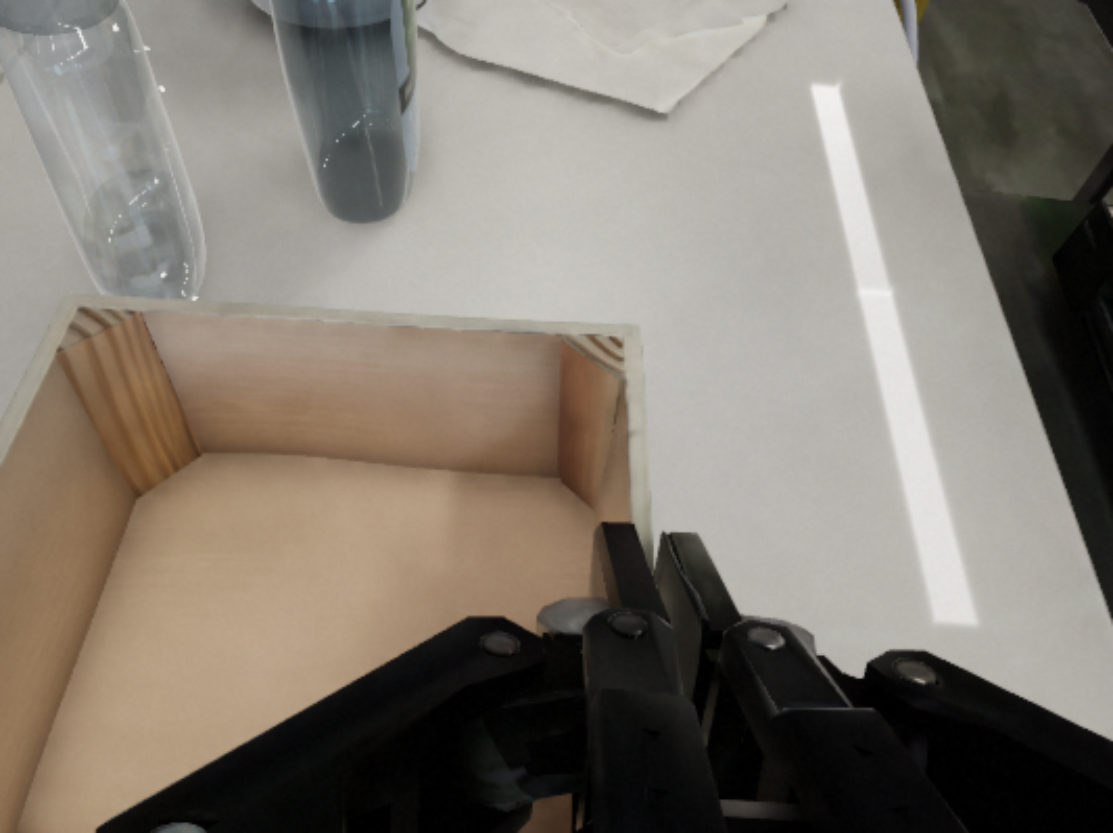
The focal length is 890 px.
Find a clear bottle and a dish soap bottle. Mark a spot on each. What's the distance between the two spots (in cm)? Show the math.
Clear bottle: pixel (111, 101), depth ≈ 27.4 cm
Dish soap bottle: pixel (339, 57), depth ≈ 30.0 cm
Difference in the image plane ≈ 7.0 cm
Depth difference = 30.0 - 27.4 = 2.6 cm
Straight-line distance = √(difference in the image plane² + depth difference²) = √(7.0² + 2.6²) = 7.5 cm
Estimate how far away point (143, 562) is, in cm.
22.4
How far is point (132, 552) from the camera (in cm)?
22.6
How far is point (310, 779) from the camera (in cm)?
8.8
